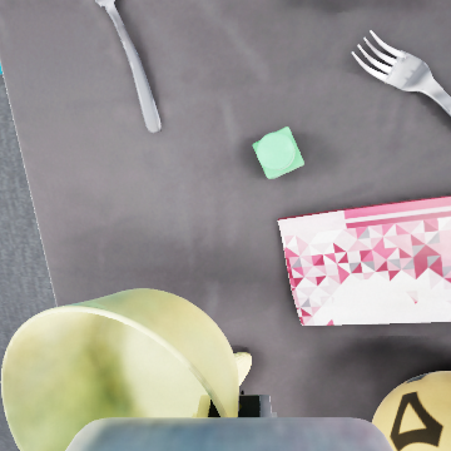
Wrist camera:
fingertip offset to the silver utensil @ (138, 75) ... left by 94 mm, up by 200 mm, forward by 153 mm
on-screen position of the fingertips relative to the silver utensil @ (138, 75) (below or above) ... below
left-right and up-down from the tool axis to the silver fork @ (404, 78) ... right by 126 mm, up by 182 mm
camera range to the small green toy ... 179 mm
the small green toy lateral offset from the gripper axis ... right by 34 mm
